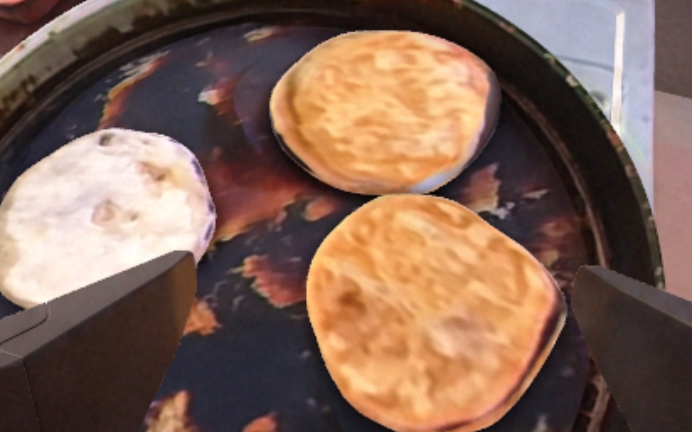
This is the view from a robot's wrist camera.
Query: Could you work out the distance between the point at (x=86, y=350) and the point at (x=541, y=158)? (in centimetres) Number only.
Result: 41.4
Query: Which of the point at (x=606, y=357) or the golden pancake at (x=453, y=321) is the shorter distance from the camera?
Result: point at (x=606, y=357)
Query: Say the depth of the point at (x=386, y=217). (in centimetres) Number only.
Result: 38.3
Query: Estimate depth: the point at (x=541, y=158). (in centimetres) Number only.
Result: 42.1
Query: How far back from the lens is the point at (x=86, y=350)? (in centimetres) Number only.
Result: 7.0
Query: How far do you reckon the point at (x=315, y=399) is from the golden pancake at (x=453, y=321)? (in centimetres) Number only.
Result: 11.3
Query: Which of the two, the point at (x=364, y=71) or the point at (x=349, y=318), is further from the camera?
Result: point at (x=364, y=71)
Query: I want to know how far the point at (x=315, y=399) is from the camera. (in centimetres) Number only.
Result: 34.3
